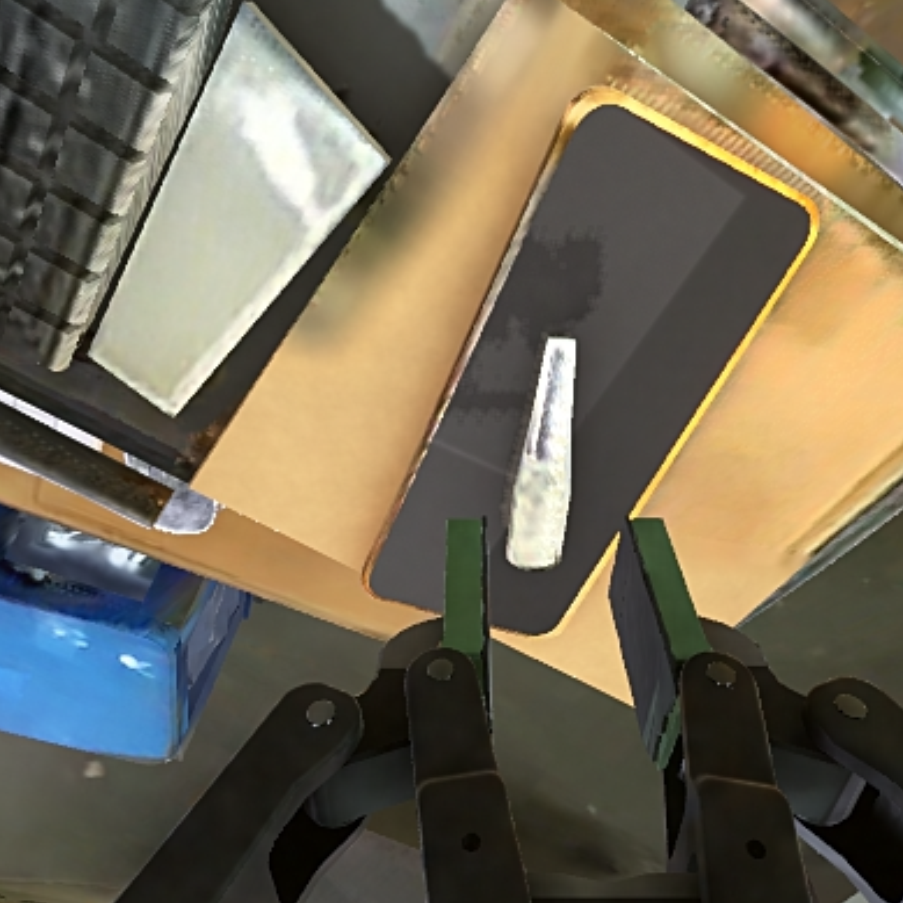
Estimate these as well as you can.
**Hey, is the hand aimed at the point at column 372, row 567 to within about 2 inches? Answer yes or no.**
no

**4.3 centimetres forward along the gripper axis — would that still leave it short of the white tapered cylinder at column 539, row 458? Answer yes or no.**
yes

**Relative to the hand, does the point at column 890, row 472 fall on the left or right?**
right

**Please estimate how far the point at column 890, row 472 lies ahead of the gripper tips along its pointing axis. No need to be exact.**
around 8 centimetres

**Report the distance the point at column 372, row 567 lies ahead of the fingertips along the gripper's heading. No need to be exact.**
around 6 centimetres

